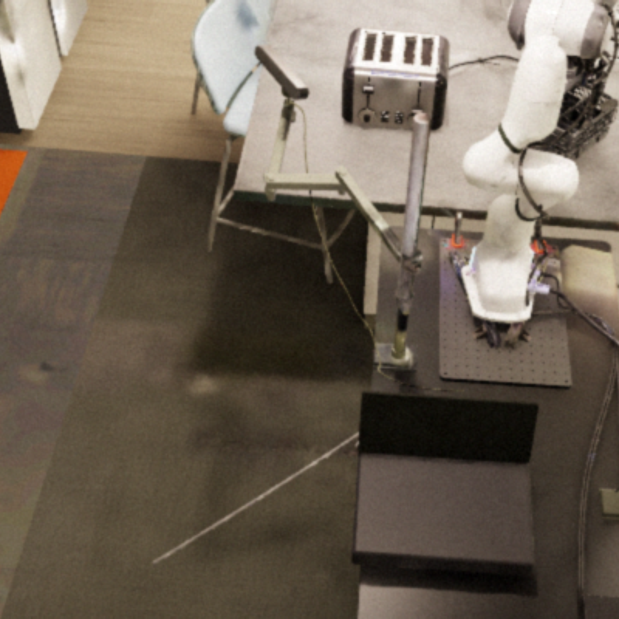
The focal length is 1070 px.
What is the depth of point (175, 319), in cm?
381.4
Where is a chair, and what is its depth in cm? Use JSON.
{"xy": [223, 70], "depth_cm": 359.0}
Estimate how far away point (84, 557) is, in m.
3.19
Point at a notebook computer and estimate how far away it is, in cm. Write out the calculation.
Location: (434, 465)
Endpoints: (356, 477), (530, 488)
Apparent size = √((530 − 356)² + (488 − 477)²) = 174 px
Actual size ≈ 36.0 cm
Depth = focal length × actual size ÷ apparent size = 1070 × 36.0 ÷ 174 = 221.4 cm
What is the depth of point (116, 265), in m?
3.97
